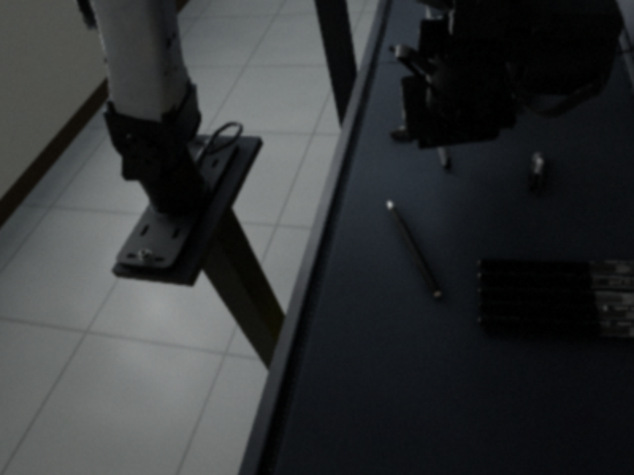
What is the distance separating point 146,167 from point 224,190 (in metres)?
0.114

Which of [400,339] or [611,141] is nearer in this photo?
[400,339]

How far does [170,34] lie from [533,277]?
0.380m

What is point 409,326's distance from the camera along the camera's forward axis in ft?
1.487

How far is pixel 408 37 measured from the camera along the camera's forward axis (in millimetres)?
774

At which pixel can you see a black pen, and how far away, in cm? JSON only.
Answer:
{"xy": [419, 257], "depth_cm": 48.7}

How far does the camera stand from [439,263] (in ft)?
1.609

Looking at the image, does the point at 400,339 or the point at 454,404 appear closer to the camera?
the point at 454,404

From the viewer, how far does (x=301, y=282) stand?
519 mm

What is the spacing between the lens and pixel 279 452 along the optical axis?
16.04 inches

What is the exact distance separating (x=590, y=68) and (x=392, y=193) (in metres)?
0.260

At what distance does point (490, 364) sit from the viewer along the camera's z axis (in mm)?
414

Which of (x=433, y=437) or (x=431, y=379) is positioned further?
(x=431, y=379)

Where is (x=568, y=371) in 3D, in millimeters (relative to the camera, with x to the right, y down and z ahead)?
(207, 110, 397)

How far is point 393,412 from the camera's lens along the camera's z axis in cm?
40.7

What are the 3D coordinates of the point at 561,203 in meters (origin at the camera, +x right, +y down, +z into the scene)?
(0.258, -0.036, 0.506)

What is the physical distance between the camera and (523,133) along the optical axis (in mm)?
584

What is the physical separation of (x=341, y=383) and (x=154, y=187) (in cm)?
28.1
